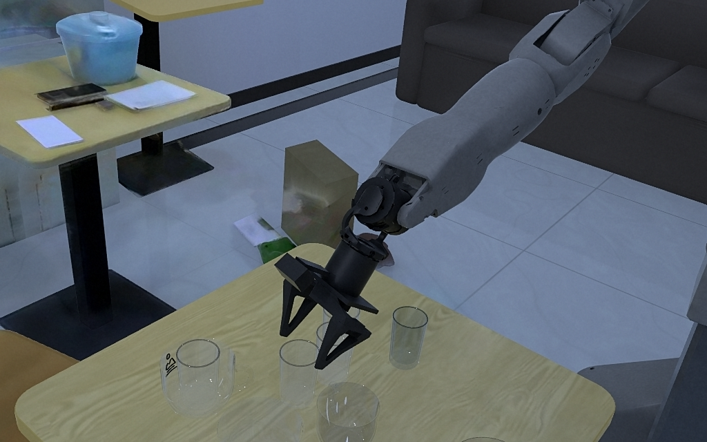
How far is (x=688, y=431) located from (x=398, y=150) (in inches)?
29.98

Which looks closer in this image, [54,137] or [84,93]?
[54,137]

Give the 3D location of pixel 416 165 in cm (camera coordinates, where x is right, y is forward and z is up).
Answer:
(8.0, 90.0, 7.1)

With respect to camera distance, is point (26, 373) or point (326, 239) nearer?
point (26, 373)

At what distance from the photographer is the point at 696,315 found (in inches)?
44.42

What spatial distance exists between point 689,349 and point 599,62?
19.66 inches

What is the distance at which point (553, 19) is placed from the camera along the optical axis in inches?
42.25

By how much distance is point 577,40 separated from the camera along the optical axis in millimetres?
1047

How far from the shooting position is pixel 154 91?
6.246 ft

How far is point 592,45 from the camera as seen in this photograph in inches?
41.19

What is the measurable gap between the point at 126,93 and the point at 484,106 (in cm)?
121.1

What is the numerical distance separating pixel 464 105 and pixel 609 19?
0.296 metres

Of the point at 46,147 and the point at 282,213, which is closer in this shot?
the point at 46,147

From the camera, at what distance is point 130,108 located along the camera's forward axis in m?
1.787

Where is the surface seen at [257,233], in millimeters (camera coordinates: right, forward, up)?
(-378, 2777, -50)

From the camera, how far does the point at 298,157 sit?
2.604 meters

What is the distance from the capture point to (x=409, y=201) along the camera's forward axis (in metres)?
0.902

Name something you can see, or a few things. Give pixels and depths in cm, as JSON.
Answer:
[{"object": "clear glass container", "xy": [340, 423], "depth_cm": 92.0}, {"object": "clear drinking glass", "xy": [413, 319], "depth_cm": 103.6}, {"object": "light blue tub", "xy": [114, 49], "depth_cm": 189.2}, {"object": "white notebook", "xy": [134, 97], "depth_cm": 185.1}]
